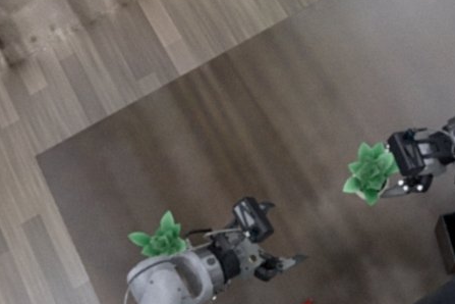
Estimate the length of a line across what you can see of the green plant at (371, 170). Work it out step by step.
Physical size ~ 8.9 cm
Edge pixels: (357, 194), (384, 150)
Apparent size = sqrt((384 - 357)**2 + (194 - 150)**2) = 52 px
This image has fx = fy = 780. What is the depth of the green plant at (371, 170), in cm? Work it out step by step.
Depth = focal length * physical size / apparent size = 780 * 8.9 / 52 = 133.5 cm
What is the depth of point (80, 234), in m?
1.585
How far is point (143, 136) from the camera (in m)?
1.634
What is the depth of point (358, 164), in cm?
131.2
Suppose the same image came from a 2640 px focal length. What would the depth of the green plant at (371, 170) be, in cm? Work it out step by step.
Depth = focal length * physical size / apparent size = 2640 * 8.9 / 52 = 451.8 cm
